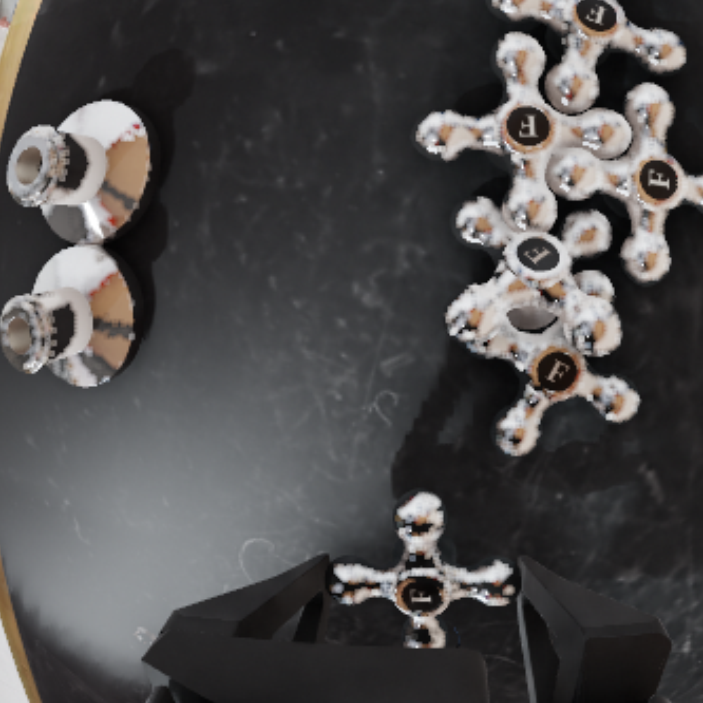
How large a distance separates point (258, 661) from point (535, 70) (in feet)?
0.55

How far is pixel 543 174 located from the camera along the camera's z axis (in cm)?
14.4

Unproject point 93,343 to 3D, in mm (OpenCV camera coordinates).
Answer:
(-100, -7, 186)

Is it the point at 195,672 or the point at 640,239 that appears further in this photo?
the point at 640,239

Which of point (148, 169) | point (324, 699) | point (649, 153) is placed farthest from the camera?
point (148, 169)

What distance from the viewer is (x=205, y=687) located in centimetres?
8.3

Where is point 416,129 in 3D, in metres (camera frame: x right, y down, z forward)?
(0.017, -0.067, 0.146)

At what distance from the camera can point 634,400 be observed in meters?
0.15

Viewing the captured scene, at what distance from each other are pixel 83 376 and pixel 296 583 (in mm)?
125

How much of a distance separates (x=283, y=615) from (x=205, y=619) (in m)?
0.03

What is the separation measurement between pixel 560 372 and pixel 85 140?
179 millimetres

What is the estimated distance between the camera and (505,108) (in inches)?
5.38

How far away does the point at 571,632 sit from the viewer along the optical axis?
9.2 cm

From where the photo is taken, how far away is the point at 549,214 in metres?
0.14

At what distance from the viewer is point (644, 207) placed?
0.14 meters

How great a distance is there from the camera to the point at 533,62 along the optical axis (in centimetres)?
13.4

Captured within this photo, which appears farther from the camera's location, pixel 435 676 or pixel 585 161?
pixel 585 161
